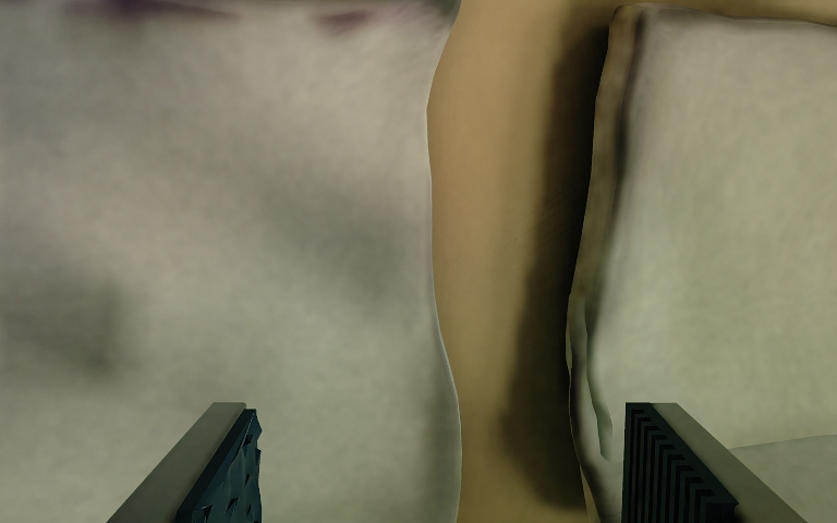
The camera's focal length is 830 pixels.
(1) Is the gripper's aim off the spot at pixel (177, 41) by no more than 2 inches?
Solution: no
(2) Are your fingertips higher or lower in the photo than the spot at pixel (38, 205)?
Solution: In the photo, the fingertips appear lower than the spot at pixel (38, 205).
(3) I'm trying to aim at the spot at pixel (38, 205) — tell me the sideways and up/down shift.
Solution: Adjust 2.9 inches left and 1.7 inches up.
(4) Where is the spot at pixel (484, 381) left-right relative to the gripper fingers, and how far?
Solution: 0.5 inches right, more or less.
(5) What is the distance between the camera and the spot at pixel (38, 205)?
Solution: It's about 6.1 inches away.
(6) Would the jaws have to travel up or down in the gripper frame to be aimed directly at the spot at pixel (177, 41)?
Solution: Move up.
